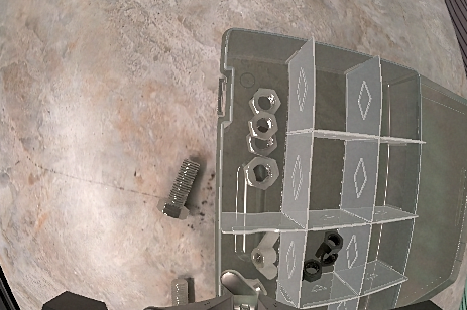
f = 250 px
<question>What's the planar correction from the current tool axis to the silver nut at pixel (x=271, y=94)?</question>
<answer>right: 1.8 centimeters; up: 15.7 centimeters</answer>
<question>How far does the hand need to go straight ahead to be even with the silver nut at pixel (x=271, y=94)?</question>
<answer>4.8 centimeters</answer>
